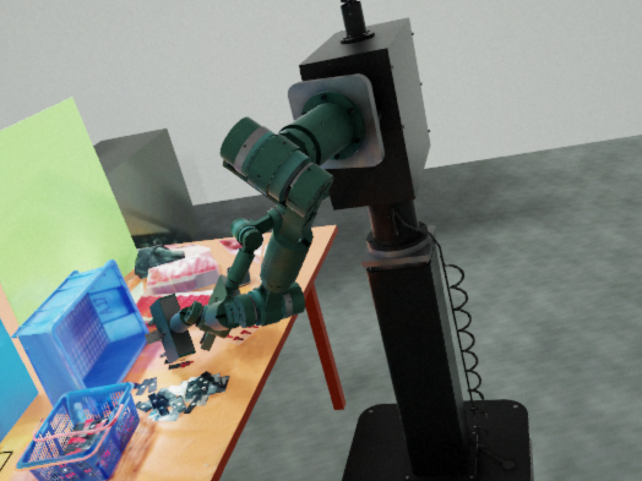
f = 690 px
- Hey, which is nearer the camera, the blue crate at x=93, y=342 or the blue basket at x=94, y=451?
- the blue basket
- camera to the point at x=321, y=196 distance pls
- roughly 101 centimeters
- depth from camera for the point at x=325, y=61
- roughly 121 centimeters
- If I'm looking through this camera, how far away is the point at x=502, y=454?
- roughly 172 centimeters
- Which is closer to where the photo was taken from, the point at x=390, y=231 or the point at x=32, y=181?
- the point at x=390, y=231
- Estimate the camera's range to the point at x=52, y=198.
- roughly 210 centimeters
